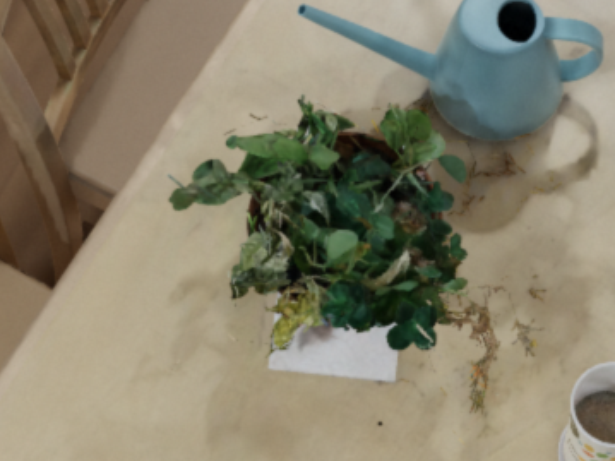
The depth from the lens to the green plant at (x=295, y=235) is 2.8m.
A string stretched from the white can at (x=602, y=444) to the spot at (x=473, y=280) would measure 0.3m.
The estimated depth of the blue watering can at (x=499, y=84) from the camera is 2.9m.
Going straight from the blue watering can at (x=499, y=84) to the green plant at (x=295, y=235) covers 0.3m.
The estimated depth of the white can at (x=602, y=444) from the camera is 2.7m.
